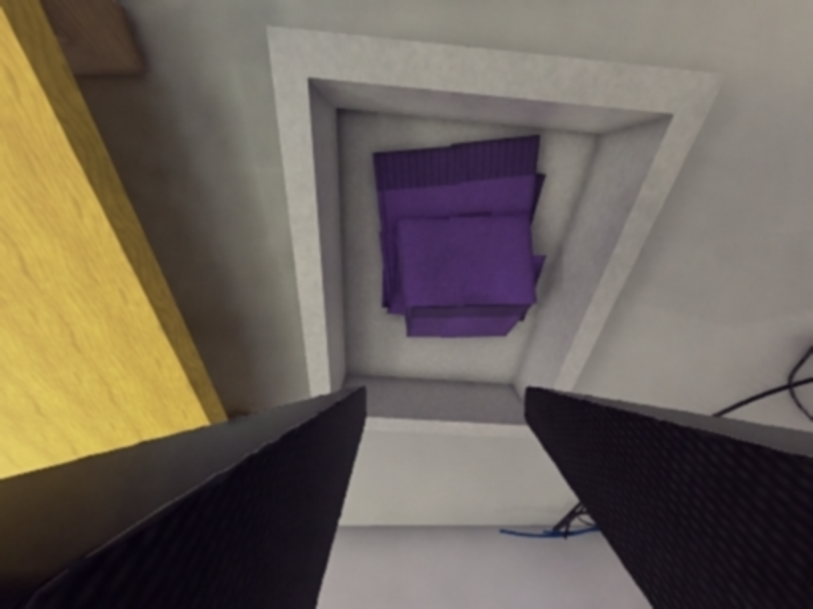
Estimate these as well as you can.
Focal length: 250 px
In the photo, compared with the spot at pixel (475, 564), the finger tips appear higher.
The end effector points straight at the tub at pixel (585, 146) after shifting 153 mm to the right and 172 mm up.
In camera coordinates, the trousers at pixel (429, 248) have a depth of 241 mm.
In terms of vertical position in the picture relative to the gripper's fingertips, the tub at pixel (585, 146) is further up.
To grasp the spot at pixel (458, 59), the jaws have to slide right.
